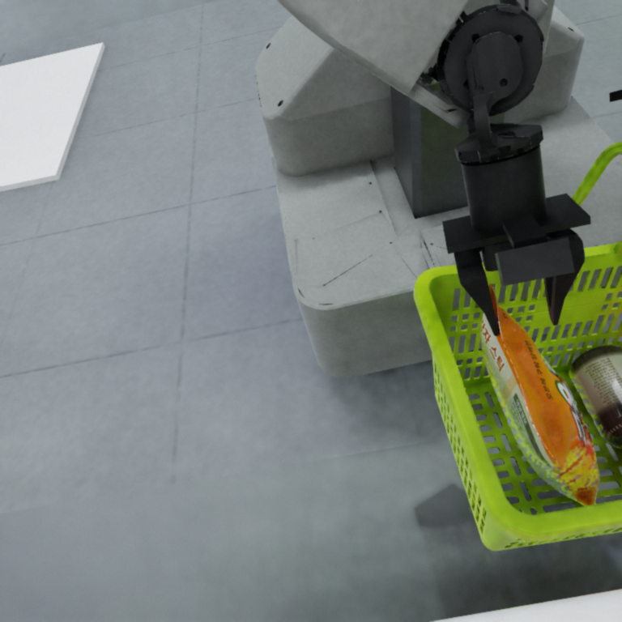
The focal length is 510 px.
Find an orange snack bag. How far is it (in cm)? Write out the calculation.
Pixel: (509, 364)
Endpoints: (503, 411), (565, 383)
Size in pixels = sqrt((565 - 503)^2 + (411 - 383)^2) = 68 px
Real size ≈ 6.0 cm
Depth = focal length * real size / size in pixels = 510 * 6.0 / 68 = 45.0 cm
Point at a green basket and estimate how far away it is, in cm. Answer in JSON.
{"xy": [496, 511], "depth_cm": 35.4}
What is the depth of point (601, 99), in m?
1.178
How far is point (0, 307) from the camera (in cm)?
113.0
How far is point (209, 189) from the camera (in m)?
1.242
